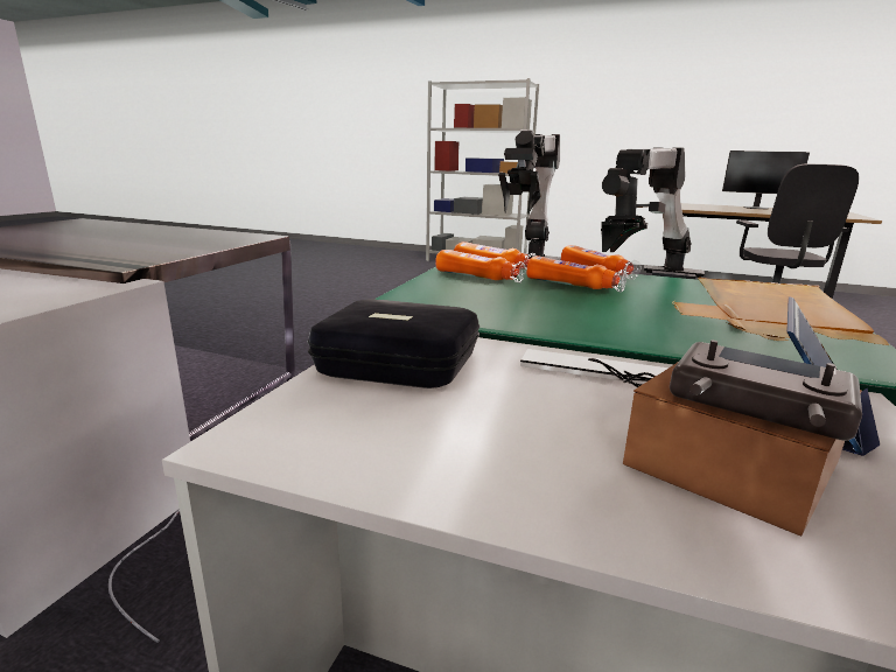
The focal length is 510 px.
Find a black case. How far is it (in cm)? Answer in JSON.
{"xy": [405, 338], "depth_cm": 86.0}
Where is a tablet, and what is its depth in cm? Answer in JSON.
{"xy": [811, 351], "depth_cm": 79.1}
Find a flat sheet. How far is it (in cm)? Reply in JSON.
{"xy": [749, 306], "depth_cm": 138.2}
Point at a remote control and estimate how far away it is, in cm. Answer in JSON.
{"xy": [699, 368], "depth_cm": 60.5}
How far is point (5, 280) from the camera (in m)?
1.484
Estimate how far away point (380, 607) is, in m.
1.139
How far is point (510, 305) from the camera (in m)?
1.350
